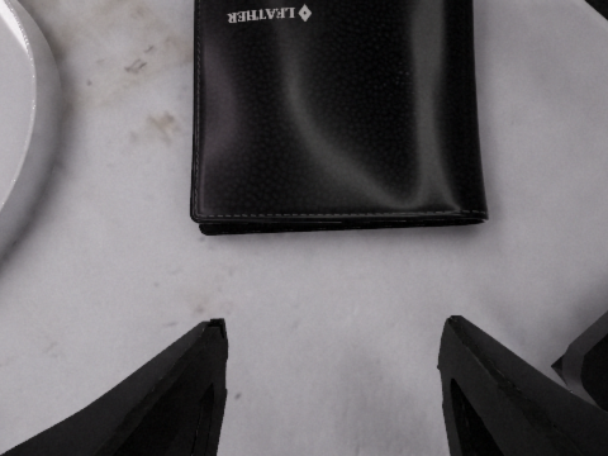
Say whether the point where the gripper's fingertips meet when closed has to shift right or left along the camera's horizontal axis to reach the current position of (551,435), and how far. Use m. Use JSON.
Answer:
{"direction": "right", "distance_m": 0.023}

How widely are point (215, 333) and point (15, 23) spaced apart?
169mm

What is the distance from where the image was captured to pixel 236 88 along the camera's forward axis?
164 mm

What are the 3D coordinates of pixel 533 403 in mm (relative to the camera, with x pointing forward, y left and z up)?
(55, -32, -24)

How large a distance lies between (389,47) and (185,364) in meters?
0.140

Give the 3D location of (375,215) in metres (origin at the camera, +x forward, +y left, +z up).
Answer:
(0.152, -0.027, 0.005)

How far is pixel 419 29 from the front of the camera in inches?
6.36

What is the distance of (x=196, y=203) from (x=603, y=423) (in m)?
0.137

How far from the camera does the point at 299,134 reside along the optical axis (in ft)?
0.517

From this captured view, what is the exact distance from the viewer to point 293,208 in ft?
0.506

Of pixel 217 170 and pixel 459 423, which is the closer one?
pixel 459 423

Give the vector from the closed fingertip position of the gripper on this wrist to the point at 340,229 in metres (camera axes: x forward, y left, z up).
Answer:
(0.069, -0.008, 0.025)

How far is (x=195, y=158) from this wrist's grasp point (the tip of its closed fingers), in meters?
0.097

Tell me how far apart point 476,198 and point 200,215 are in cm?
10.2

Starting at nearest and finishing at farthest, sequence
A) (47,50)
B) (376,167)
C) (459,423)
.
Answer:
(459,423) < (376,167) < (47,50)

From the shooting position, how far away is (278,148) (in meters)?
0.157

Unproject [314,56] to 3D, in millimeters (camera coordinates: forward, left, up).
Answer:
(161, -4, 67)

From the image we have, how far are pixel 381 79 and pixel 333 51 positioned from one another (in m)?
0.022

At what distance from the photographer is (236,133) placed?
0.161 m

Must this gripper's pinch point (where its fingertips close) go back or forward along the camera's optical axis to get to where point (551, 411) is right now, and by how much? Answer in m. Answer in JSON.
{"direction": "back", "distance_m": 0.044}

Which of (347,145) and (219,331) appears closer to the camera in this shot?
(219,331)

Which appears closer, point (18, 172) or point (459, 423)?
point (459, 423)

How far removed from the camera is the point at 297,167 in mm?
156

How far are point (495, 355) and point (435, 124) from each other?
10.6cm

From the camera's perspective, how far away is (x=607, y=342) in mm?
115

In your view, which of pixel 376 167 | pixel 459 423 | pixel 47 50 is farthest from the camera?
pixel 47 50

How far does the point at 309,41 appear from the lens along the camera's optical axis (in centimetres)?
16.2
